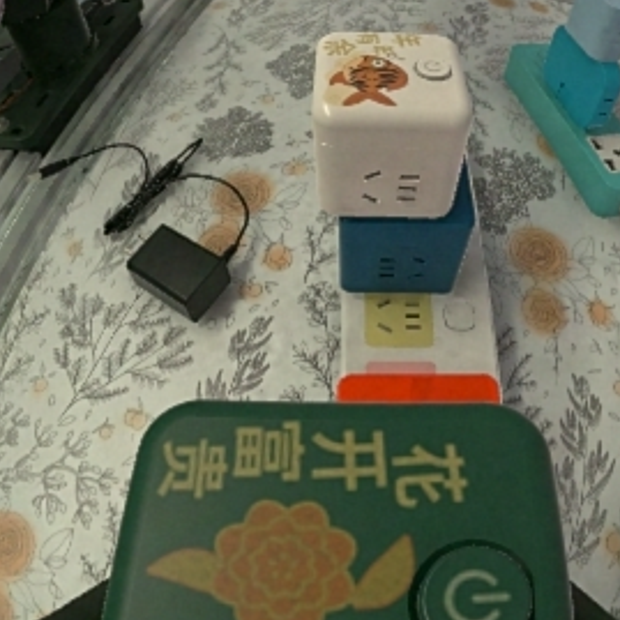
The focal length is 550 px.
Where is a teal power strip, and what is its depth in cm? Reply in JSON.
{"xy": [607, 180], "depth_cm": 31.1}
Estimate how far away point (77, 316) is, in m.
0.310
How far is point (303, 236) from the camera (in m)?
0.331
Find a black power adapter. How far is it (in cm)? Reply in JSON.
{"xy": [183, 261], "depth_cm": 29.3}
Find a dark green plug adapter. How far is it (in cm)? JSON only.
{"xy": [280, 579], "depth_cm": 5.7}
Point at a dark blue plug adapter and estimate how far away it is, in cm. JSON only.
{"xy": [399, 261], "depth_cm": 24.9}
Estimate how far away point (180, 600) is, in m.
0.055
